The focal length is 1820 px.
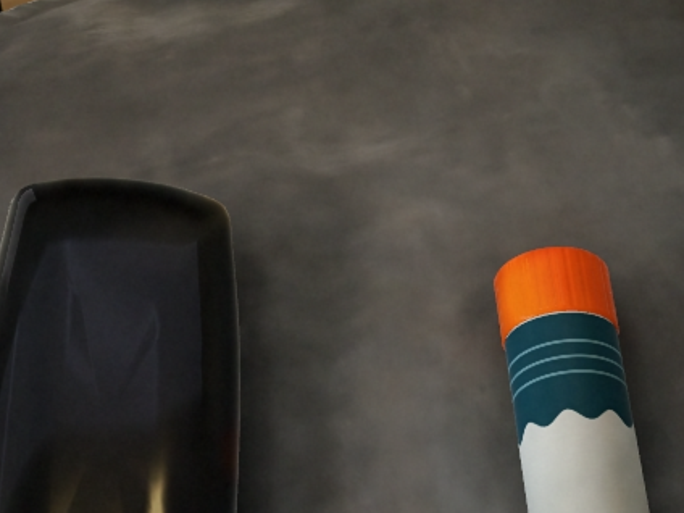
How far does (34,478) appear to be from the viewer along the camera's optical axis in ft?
1.307

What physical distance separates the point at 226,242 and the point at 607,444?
11.0 centimetres

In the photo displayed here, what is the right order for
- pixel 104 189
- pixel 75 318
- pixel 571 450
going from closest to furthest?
pixel 571 450 → pixel 75 318 → pixel 104 189

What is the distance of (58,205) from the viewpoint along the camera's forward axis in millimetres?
448

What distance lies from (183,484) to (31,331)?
0.054m

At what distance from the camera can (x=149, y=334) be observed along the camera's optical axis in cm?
42.4

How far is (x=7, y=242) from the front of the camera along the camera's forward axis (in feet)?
1.454

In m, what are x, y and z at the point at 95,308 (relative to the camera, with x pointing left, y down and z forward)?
(0.058, 0.012, 0.427)

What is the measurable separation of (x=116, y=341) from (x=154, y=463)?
3.4 centimetres

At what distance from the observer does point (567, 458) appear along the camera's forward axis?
0.398 metres

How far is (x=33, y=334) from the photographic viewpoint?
0.421m

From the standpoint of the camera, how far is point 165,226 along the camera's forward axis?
44.6 cm

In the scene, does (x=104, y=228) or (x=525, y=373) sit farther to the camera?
(x=104, y=228)

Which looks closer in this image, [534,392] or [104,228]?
[534,392]

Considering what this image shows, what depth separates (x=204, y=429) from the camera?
411mm

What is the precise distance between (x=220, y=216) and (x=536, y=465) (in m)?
0.106

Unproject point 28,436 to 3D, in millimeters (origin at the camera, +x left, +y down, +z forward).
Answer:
(70, 40, 404)
